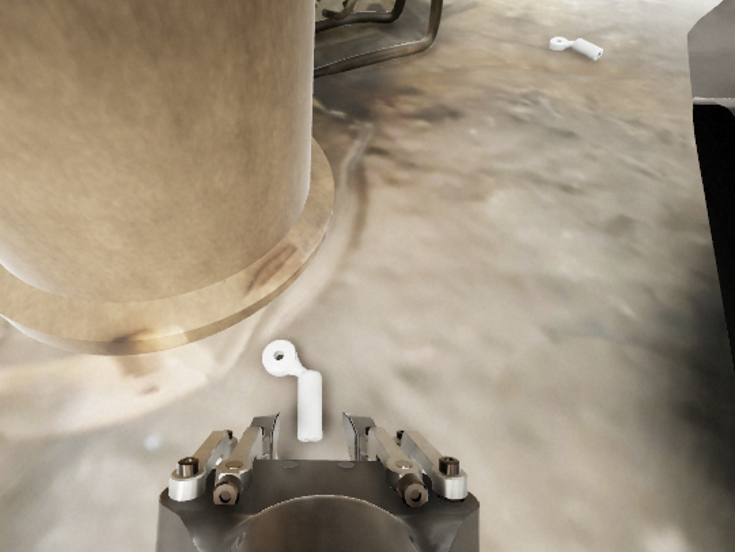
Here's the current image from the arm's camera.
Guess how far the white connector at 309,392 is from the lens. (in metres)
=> 0.222 metres
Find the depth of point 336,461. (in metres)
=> 0.132 metres
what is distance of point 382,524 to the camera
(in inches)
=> 3.2 inches
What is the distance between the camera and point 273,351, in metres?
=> 0.238 metres
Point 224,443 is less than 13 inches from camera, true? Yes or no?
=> Yes
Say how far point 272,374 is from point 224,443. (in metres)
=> 0.105 metres
